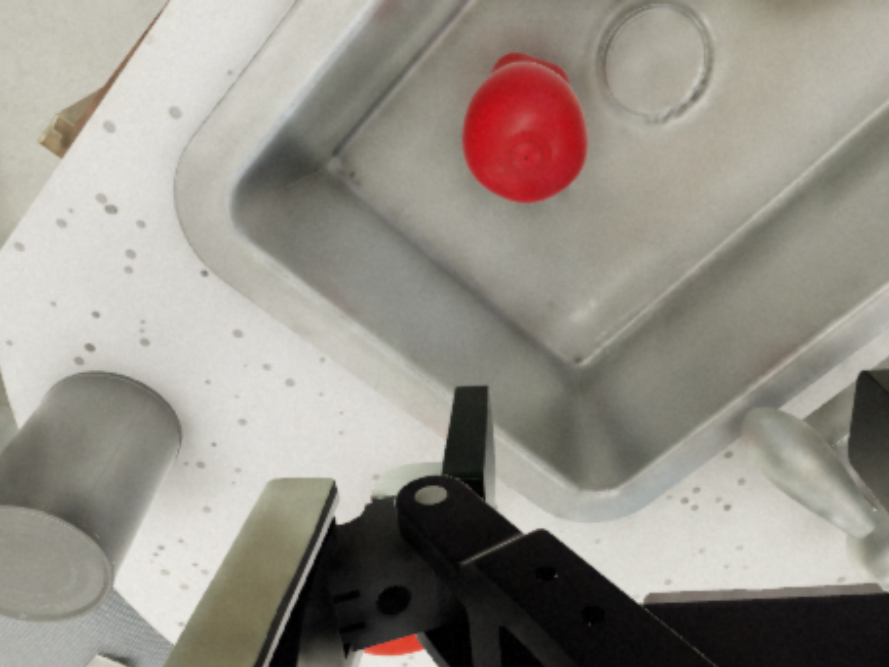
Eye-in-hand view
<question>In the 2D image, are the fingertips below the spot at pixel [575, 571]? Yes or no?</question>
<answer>no</answer>
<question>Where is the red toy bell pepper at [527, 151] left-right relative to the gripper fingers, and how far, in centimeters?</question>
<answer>3.1 left</answer>
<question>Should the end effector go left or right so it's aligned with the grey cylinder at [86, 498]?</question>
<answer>left</answer>
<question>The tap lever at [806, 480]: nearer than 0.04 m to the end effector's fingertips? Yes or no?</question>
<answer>no</answer>
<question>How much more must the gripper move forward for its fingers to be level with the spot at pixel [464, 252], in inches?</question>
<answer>5.4</answer>
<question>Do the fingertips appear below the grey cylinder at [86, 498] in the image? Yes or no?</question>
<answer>no</answer>
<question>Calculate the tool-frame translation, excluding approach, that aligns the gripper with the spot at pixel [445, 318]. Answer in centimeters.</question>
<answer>5.9 left, 2.4 down</answer>
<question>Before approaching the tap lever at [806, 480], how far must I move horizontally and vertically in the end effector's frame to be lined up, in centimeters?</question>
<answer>5.3 right, 5.3 down</answer>
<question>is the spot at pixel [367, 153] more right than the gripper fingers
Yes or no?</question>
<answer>no</answer>
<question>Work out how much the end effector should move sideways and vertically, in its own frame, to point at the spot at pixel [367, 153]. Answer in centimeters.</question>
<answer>8.6 left, 2.9 up</answer>
